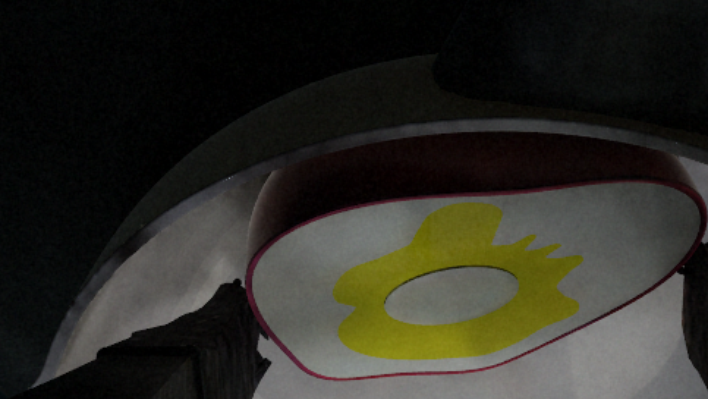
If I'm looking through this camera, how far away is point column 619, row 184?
0.116 m
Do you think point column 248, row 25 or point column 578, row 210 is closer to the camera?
Point column 578, row 210
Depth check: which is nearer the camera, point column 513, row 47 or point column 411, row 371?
Point column 513, row 47
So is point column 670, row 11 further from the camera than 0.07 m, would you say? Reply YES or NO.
YES
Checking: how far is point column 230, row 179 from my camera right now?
0.118 m
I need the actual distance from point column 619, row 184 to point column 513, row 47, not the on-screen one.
0.019 m
